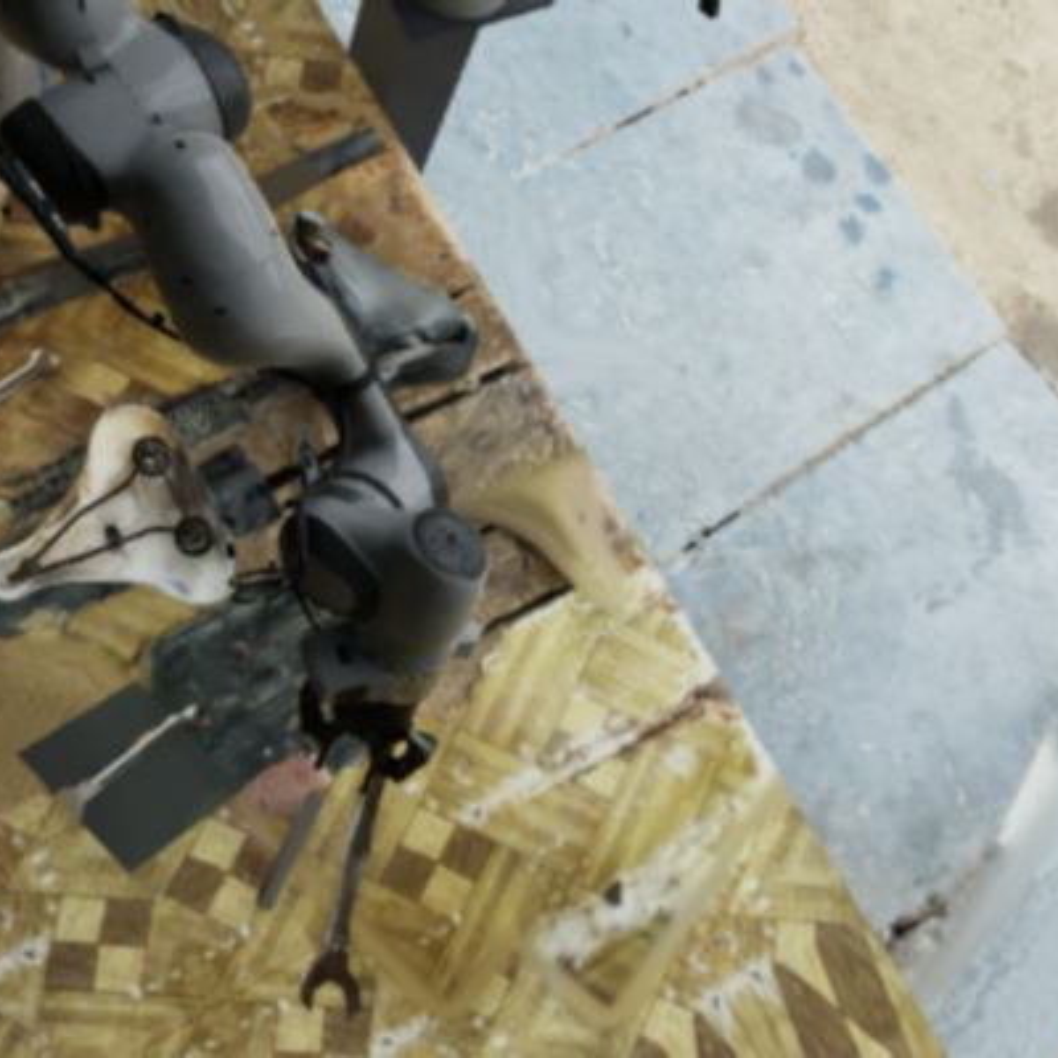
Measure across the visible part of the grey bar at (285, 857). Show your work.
Actual size: about 12.7 cm
Edges: (261, 909), (317, 793)
Size in pixels = sqrt((317 - 261)^2 + (909 - 793)^2) = 129 px
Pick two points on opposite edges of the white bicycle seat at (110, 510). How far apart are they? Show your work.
Actual size: about 18.7 cm
Edges: (108, 581), (113, 407)
Size in pixels = sqrt((113 - 108)^2 + (581 - 407)^2) = 174 px
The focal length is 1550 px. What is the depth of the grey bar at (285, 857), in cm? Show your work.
Depth = focal length * actual size / size in pixels = 1550 * 12.7 / 129 = 152.6 cm
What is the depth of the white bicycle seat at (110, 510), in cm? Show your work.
Depth = focal length * actual size / size in pixels = 1550 * 18.7 / 174 = 166.6 cm
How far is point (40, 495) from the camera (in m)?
1.622
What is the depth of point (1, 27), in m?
1.258
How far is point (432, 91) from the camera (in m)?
2.132
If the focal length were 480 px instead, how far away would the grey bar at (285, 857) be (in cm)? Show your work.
Depth = focal length * actual size / size in pixels = 480 * 12.7 / 129 = 47.3 cm
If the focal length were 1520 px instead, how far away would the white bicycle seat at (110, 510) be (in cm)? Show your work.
Depth = focal length * actual size / size in pixels = 1520 * 18.7 / 174 = 163.4 cm
